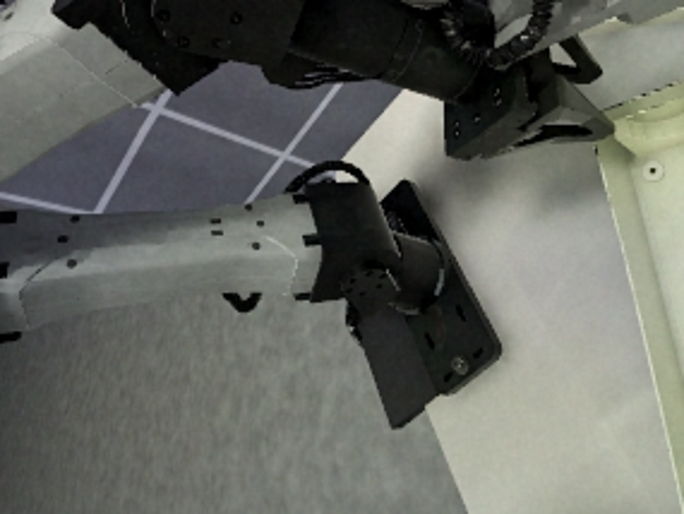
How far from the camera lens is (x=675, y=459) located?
29.2cm

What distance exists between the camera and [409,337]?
517 millimetres

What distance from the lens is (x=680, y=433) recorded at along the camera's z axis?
0.309 metres

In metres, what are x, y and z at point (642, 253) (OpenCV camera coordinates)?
(0.198, -0.006, 0.343)

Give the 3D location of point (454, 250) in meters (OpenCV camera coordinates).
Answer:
(0.109, -0.013, 0.500)

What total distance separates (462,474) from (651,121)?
0.306 metres

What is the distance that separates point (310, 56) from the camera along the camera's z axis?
0.256m

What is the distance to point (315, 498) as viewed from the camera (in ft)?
5.509

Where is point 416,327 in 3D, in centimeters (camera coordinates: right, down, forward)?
(7.2, 5.4, 50.1)

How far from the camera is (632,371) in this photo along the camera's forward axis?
37.2cm

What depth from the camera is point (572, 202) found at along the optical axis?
417 mm

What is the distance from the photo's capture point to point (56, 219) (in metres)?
0.358

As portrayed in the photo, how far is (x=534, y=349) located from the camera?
42.8cm
